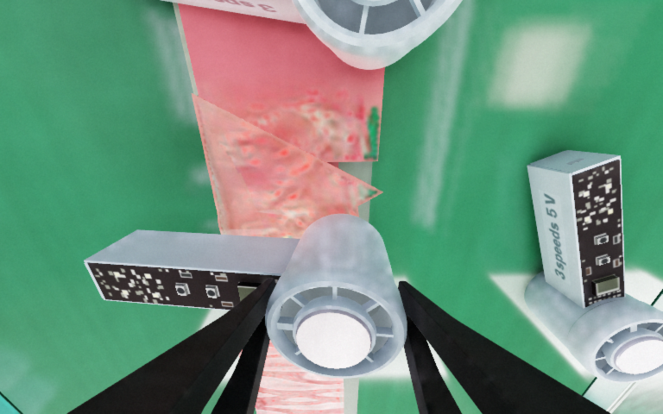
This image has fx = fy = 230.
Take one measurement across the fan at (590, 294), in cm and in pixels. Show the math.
True size ≈ 15.8 cm
Endpoints: (552, 155), (614, 382)
Size in the image = √((614 − 552)² + (382 − 155)²) = 235 px
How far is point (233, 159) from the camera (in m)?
0.145
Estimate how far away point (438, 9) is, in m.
0.064
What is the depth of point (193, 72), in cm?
12.6
